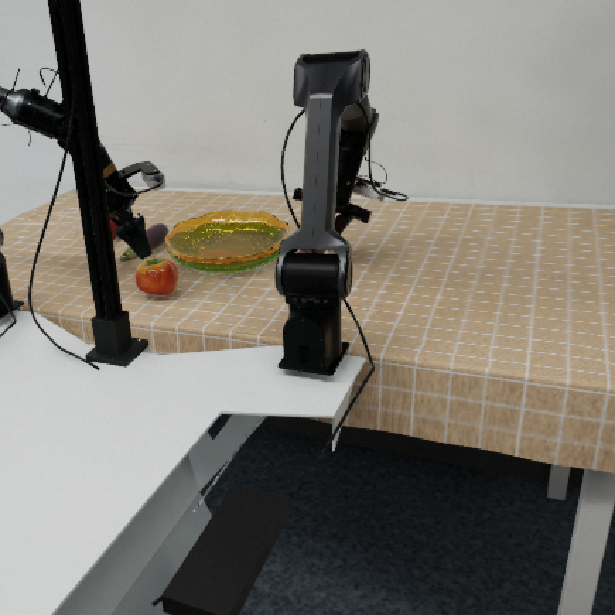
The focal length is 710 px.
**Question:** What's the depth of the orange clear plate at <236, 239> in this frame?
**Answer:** 4.8 feet

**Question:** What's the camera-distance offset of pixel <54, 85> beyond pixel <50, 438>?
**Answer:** 3.5 feet

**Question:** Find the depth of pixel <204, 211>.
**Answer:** 5.7 feet

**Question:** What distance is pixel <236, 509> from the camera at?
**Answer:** 2.6 feet

